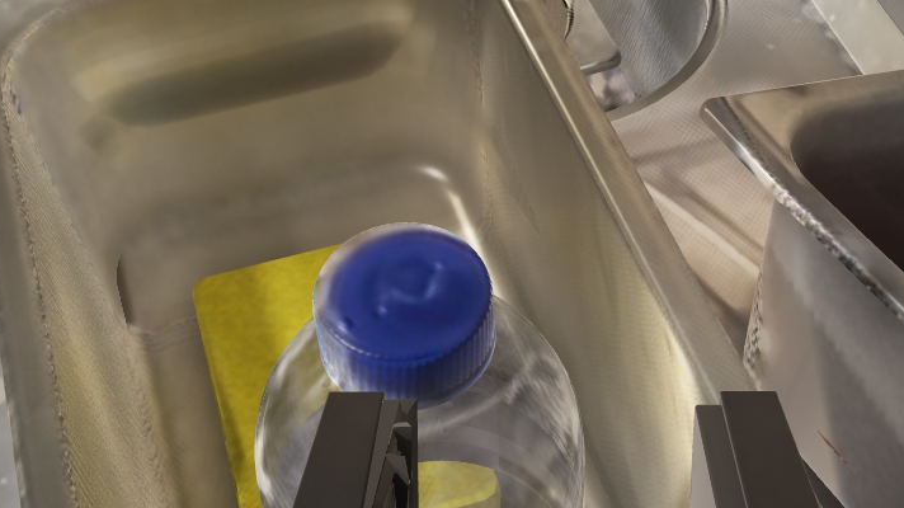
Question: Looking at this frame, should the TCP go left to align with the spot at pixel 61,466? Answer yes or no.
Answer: Yes.

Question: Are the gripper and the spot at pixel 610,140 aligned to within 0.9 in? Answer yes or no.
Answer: No.

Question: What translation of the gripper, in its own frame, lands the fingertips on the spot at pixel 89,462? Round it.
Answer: Left: 4 in, down: 4 in, forward: 7 in.

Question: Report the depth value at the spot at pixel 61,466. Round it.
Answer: Around 14 in.

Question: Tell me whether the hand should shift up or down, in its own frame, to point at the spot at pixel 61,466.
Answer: Down.

